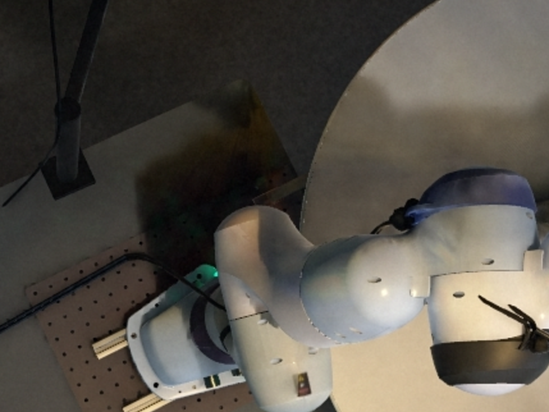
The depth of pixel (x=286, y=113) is 2.67 metres.
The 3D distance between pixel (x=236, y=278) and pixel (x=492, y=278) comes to 0.35 metres.
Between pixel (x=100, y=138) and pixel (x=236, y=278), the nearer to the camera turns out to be pixel (x=236, y=278).
